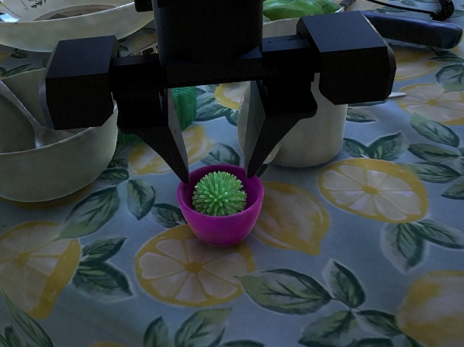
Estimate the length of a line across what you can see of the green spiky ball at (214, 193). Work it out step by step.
Real span ≈ 3.7 cm
Edges: (193, 193), (246, 193)
Span in the image = 246 - 193 = 53 px
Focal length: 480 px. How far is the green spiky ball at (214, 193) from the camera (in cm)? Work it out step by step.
Depth = focal length · real span / span in the image = 480 · 3.7 / 53 = 33.5 cm
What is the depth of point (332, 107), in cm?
36.3
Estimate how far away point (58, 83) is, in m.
0.249
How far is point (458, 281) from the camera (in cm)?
28.4
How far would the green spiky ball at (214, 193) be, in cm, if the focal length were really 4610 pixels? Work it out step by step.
Depth = focal length · real span / span in the image = 4610 · 3.7 / 53 = 321.8 cm
